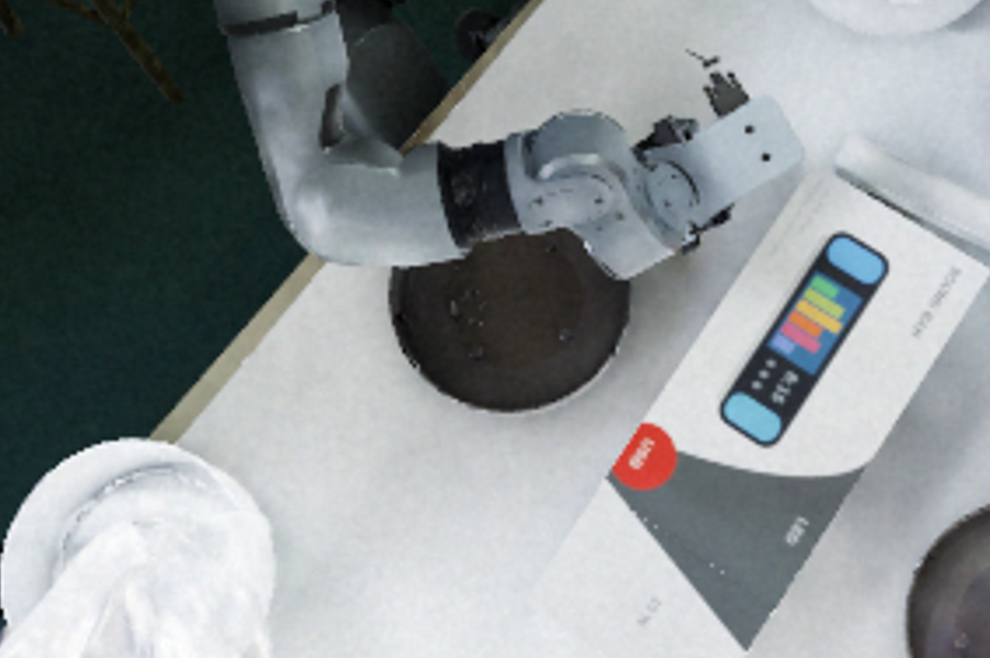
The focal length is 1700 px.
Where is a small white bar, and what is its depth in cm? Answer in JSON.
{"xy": [886, 173], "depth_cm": 121.5}
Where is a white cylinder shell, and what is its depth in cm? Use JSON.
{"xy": [848, 1], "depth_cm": 121.6}
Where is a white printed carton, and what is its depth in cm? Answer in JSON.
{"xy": [662, 586], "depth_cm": 108.5}
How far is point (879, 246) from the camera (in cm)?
112.8
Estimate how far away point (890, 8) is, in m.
1.20
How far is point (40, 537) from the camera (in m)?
1.20
